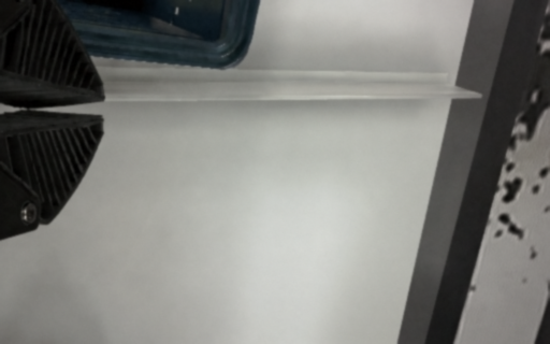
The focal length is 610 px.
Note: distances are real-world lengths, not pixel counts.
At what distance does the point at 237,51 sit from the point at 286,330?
0.348 metres

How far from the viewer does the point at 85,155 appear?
186 millimetres

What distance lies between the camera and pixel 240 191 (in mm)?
481

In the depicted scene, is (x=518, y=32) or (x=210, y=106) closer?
(x=210, y=106)

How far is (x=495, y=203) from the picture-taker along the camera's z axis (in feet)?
5.859

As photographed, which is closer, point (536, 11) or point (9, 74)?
point (9, 74)

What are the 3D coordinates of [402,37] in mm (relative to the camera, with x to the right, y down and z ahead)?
(105, -111, 503)

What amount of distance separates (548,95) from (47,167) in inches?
70.58

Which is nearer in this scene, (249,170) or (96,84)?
(96,84)

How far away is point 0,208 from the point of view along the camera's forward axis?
0.462 ft

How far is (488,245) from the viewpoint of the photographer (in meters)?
1.835

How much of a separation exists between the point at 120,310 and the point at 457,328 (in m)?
1.636

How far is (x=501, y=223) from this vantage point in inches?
71.92

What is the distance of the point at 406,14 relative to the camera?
497mm

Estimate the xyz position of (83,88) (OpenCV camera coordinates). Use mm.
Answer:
(-56, -24, 178)

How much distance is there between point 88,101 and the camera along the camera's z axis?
0.190 m

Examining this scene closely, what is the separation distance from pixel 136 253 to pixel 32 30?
32.0 centimetres
